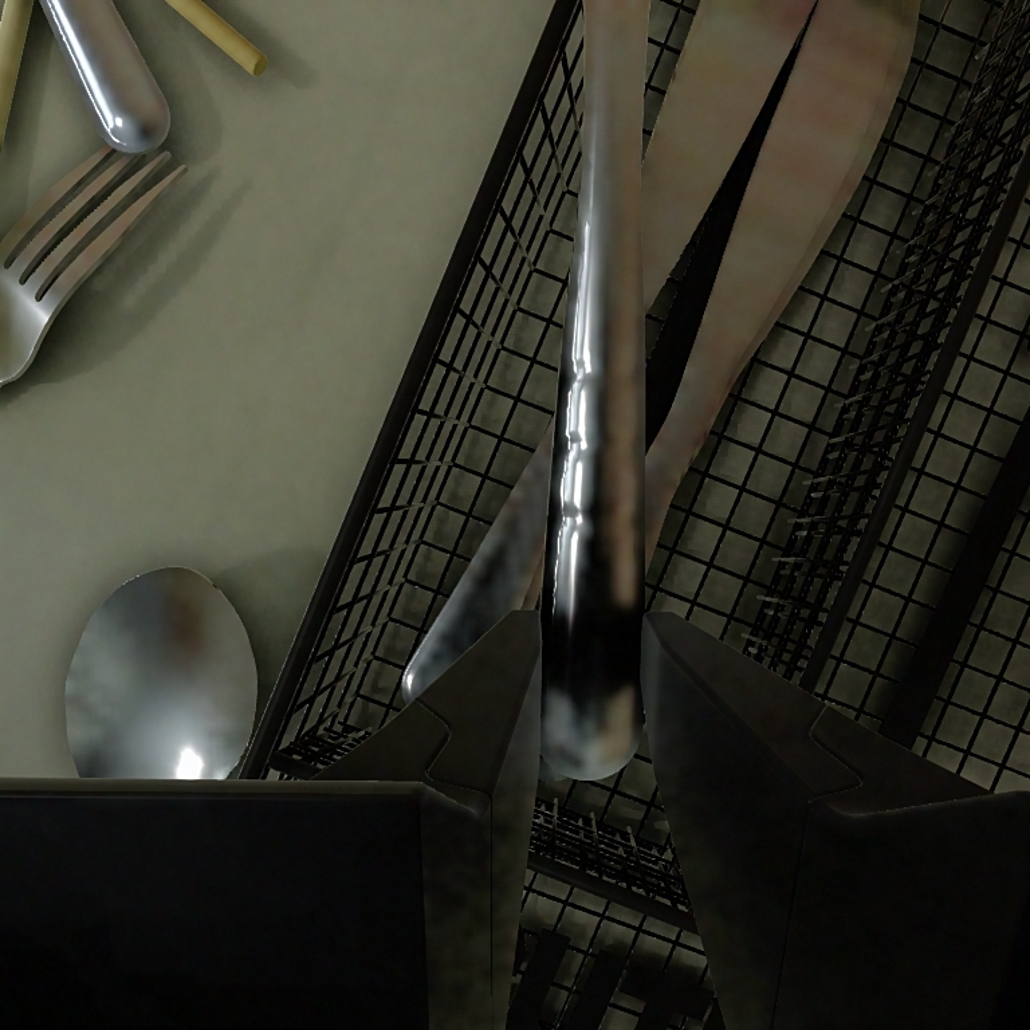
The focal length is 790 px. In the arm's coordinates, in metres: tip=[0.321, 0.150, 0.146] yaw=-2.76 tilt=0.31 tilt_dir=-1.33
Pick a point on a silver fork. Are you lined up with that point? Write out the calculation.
Silver fork: pixel (20, 325)
Going straight down, the gripper lands at: (542, 582)
Error right in the image ≈ -0.113 m
Error up in the image ≈ 0.056 m
Image right, in the arm's axes = (cos(yaw), sin(yaw)) = (cos(-2.76), sin(-2.76)) = (-0.928, -0.372)
Image up, in the arm's axes = (-sin(yaw), cos(yaw)) = (0.372, -0.928)
Move = error right * image right + error up * image up = -0.113 * (-0.928, -0.372) + 0.056 * (0.372, -0.928) = (0.126, -0.010) m
New position = tip + move = (0.321, 0.150) + (0.126, -0.010) = (0.447, 0.140) m
Length of the move = sqrt(0.126^2 + (-0.010)^2) = 0.126 m
Lined up (within 0.02 m)? 0.126 >= 0.02, so no
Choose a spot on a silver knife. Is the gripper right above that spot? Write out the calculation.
Silver knife: pixel (783, 196)
Going straight down, the gripper lands at: (542, 582)
Error right in the image ≈ 0.052 m
Error up in the image ≈ 0.088 m
Image right, in the arm's axes = (cos(yaw), sin(yaw)) = (cos(-2.76), sin(-2.76)) = (-0.928, -0.372)
Image up, in the arm's axes = (-sin(yaw), cos(yaw)) = (0.372, -0.928)
Move = error right * image right + error up * image up = 0.052 * (-0.928, -0.372) + 0.088 * (0.372, -0.928) = (-0.016, -0.101) m
New position = tip + move = (0.321, 0.150) + (-0.016, -0.101) = (0.305, 0.049) m
Length of the move = sqrt((-0.016)^2 + (-0.101)^2) = 0.102 m
Lined up (within 0.02 m)? 0.102 >= 0.02, so no
